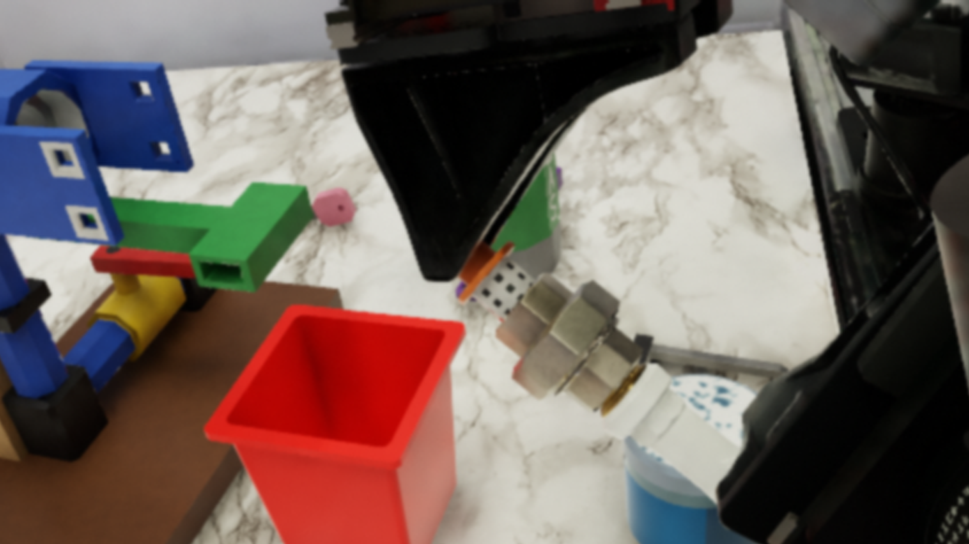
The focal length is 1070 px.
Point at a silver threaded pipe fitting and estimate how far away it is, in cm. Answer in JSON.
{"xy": [583, 337], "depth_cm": 33.8}
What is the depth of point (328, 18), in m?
0.296
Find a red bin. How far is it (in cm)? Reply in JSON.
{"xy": [314, 454], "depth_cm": 43.5}
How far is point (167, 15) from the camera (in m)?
1.004
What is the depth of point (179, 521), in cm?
51.4
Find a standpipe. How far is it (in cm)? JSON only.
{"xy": [98, 472], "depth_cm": 55.1}
